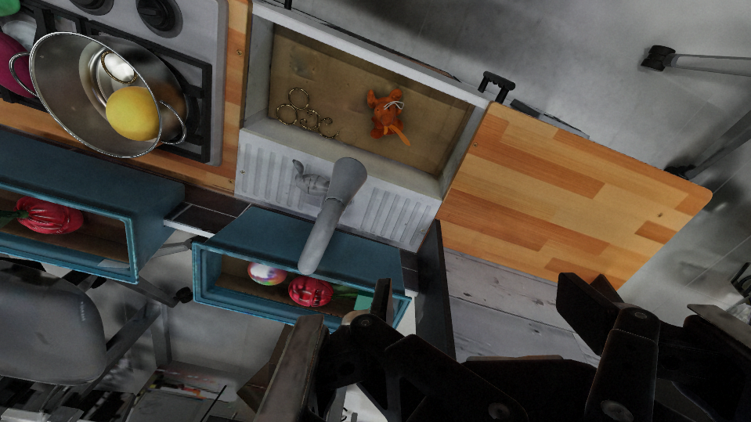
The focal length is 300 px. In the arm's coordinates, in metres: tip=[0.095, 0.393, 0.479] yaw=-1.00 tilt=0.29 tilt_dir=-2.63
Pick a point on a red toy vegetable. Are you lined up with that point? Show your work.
Red toy vegetable: at (323, 294)
Going straight down, the gripper lands at: (429, 117)
Offset right in the picture ≈ -0.154 m
Offset up in the picture ≈ -0.166 m
Picture right, in the arm's axes = (cos(yaw), sin(yaw)) = (cos(-1.00), sin(-1.00)) = (0.540, -0.841)
Picture up, in the arm's axes = (-sin(yaw), cos(yaw)) = (0.841, 0.540)
Move = offset right × picture right + offset up × picture up = -0.154 × (0.540, -0.841) + (-0.166) × (0.841, 0.540) = (-0.223, 0.040) m
New position = tip + move = (0.095, 0.393) + (-0.223, 0.040) = (-0.128, 0.433) m
Length of the move = √((-0.223)² + 0.040²) = 0.227 m
Lined up (within 0.02 m)? 0.227 ≥ 0.02, so no
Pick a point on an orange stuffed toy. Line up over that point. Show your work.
Orange stuffed toy: at (384, 111)
Going straight down, the gripper lands at: (429, 117)
Offset right in the picture ≈ -0.073 m
Offset up in the picture ≈ 0.021 m
Picture right, in the arm's axes = (cos(yaw), sin(yaw)) = (cos(-1.00), sin(-1.00)) = (0.540, -0.841)
Picture up, in the arm's axes = (-sin(yaw), cos(yaw)) = (0.841, 0.540)
Move = offset right × picture right + offset up × picture up = -0.073 × (0.540, -0.841) + 0.021 × (0.841, 0.540) = (-0.022, 0.073) m
New position = tip + move = (0.095, 0.393) + (-0.022, 0.073) = (0.073, 0.466) m
Length of the move = √((-0.022)² + 0.073²) = 0.076 m
Lined up before moving (within 0.02 m)? 0.076 ≥ 0.02, so no
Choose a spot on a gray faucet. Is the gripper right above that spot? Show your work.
Gray faucet: at (345, 167)
Going straight down, the gripper lands at: (429, 117)
Offset right in the picture ≈ -0.099 m
Offset up in the picture ≈ 0.008 m (measured parallel to the ground, though from here the point appears below the landing spot)
Picture right, in the arm's axes = (cos(yaw), sin(yaw)) = (cos(-1.00), sin(-1.00)) = (0.540, -0.841)
Picture up, in the arm's axes = (-sin(yaw), cos(yaw)) = (0.841, 0.540)
Move = offset right × picture right + offset up × picture up = -0.099 × (0.540, -0.841) + 0.008 × (0.841, 0.540) = (-0.047, 0.088) m
New position = tip + move = (0.095, 0.393) + (-0.047, 0.088) = (0.048, 0.481) m
Length of the move = √((-0.047)² + 0.088²) = 0.100 m
Lined up (within 0.02 m)? 0.100 ≥ 0.02, so no
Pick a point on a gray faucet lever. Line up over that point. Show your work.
Gray faucet lever: at (308, 182)
Going straight down, the gripper lands at: (429, 117)
Offset right in the picture ≈ -0.183 m
Offset up in the picture ≈ -0.051 m
Picture right, in the arm's axes = (cos(yaw), sin(yaw)) = (cos(-1.00), sin(-1.00)) = (0.540, -0.841)
Picture up, in the arm's axes = (-sin(yaw), cos(yaw)) = (0.841, 0.540)
Move = offset right × picture right + offset up × picture up = -0.183 × (0.540, -0.841) + (-0.051) × (0.841, 0.540) = (-0.142, 0.126) m
New position = tip + move = (0.095, 0.393) + (-0.142, 0.126) = (-0.047, 0.519) m
Length of the move = √((-0.142)² + 0.126²) = 0.190 m
Lined up before moving (within 0.02 m)? 0.190 ≥ 0.02, so no
